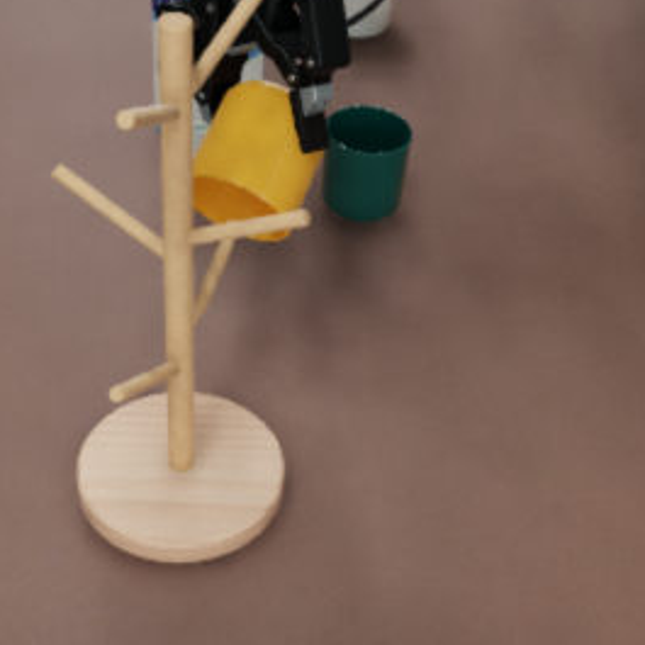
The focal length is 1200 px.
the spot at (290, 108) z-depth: 73.0 cm.
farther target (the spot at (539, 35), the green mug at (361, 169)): The spot at (539, 35).
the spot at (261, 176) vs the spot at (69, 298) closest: The spot at (261, 176).
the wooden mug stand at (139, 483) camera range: 76.8 cm.
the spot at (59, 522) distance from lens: 76.6 cm.
